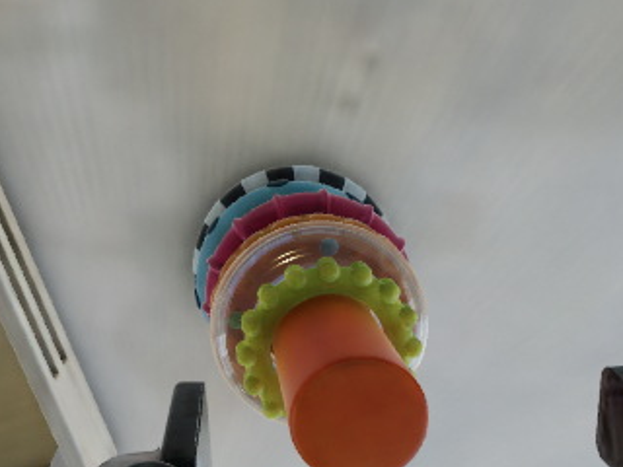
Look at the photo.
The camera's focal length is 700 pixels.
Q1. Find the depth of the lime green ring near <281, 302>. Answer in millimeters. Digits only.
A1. 248

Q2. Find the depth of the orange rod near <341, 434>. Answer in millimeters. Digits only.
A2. 197

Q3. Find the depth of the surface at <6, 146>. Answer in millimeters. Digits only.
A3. 352

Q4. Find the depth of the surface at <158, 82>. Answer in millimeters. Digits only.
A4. 357

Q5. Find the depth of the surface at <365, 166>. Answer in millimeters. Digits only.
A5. 380

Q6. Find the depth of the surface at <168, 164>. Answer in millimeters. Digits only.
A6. 366

